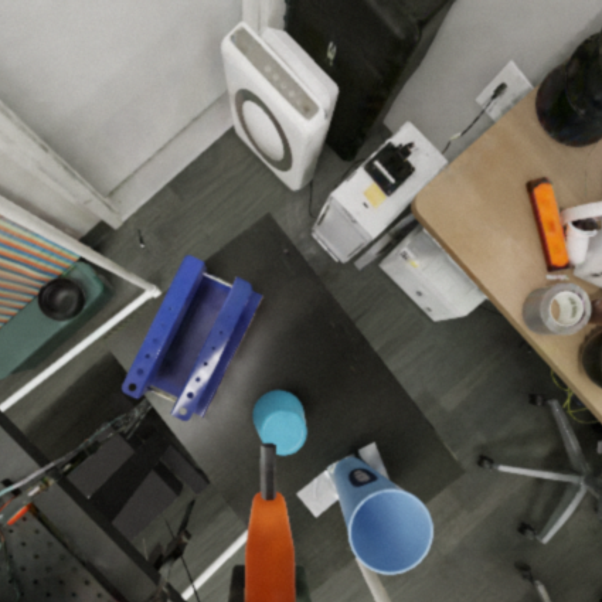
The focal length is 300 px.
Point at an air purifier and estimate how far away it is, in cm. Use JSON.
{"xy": [272, 63], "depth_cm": 95.6}
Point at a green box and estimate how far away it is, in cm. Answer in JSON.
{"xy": [3, 351], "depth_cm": 123.7}
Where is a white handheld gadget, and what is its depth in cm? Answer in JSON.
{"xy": [581, 227], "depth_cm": 65.3}
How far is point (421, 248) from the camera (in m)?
1.206
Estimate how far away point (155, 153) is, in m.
1.395
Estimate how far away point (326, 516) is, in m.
0.449
